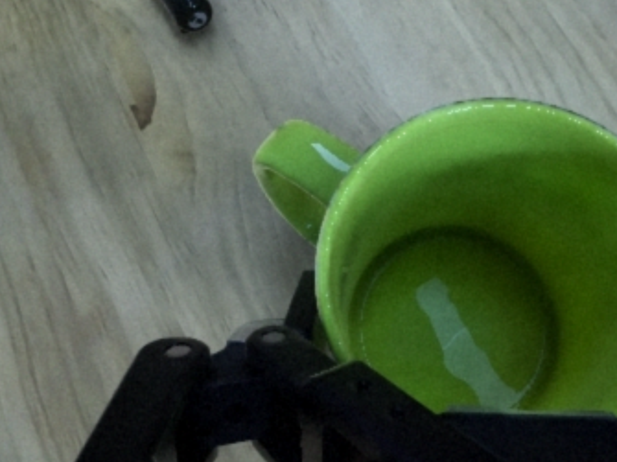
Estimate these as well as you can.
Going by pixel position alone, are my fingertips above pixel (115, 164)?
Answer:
no
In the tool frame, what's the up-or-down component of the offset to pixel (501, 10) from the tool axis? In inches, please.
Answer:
up: 3.4 inches
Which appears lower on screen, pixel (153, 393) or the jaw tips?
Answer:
pixel (153, 393)
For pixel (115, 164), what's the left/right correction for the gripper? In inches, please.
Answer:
left: 5.5 inches
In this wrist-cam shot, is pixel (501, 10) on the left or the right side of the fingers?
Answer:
right
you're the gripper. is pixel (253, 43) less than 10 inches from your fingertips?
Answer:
yes
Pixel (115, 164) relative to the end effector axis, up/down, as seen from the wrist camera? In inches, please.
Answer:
up: 1.0 inches
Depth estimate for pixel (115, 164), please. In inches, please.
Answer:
9.1 inches
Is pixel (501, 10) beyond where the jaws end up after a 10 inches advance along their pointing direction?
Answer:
no
